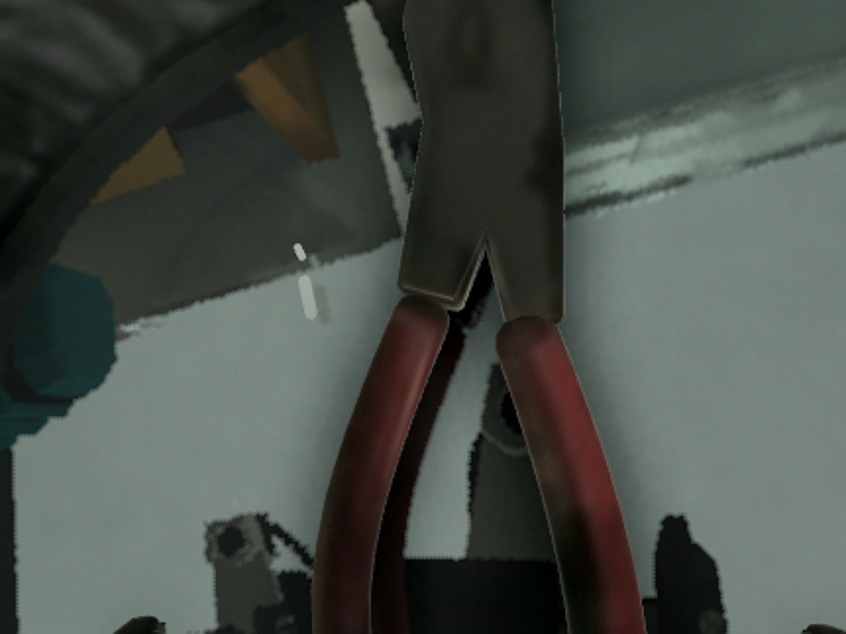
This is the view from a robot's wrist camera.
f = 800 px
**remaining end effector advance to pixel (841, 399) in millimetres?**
Only counting the approach direction, pixel (841, 399) is forward of the fingertip plane by 54 mm.

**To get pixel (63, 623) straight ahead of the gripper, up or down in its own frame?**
For pointing at pixel (63, 623), the required vertical shift in the gripper's own frame is down.

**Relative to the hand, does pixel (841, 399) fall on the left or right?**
In the photo, pixel (841, 399) is found to the right of the gripper.

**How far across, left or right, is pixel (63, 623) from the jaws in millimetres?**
The side offset from the fingertips to pixel (63, 623) works out to 73 mm left.

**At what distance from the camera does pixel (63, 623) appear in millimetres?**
The camera sees pixel (63, 623) at a depth of 139 mm.

